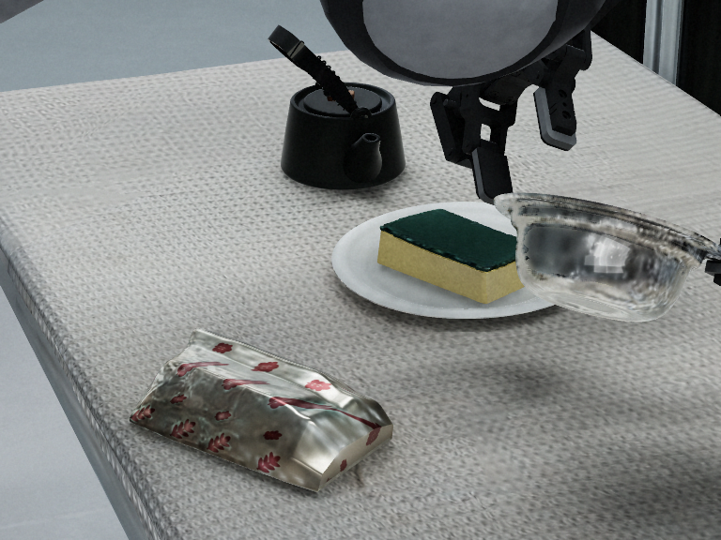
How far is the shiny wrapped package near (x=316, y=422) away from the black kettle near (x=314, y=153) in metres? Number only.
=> 0.42
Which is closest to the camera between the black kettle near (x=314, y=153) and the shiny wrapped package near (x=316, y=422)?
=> shiny wrapped package
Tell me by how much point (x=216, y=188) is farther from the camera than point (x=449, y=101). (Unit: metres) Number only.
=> 0.24
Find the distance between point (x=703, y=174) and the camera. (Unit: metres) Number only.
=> 1.63
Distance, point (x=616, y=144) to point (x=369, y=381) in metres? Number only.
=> 0.43
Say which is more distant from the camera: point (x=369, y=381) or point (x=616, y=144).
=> point (x=616, y=144)
